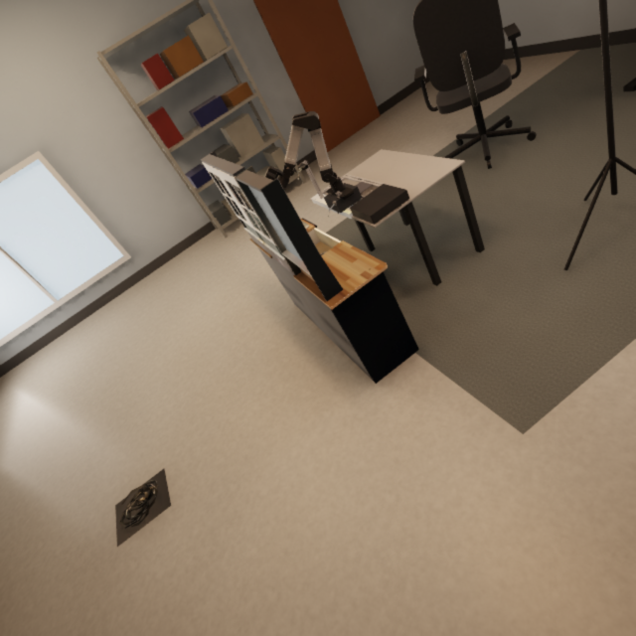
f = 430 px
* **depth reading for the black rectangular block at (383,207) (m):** 1.97
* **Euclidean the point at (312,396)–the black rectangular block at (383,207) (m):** 0.97
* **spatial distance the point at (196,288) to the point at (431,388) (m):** 2.54
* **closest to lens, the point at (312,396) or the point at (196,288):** point at (312,396)
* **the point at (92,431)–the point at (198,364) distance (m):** 0.82
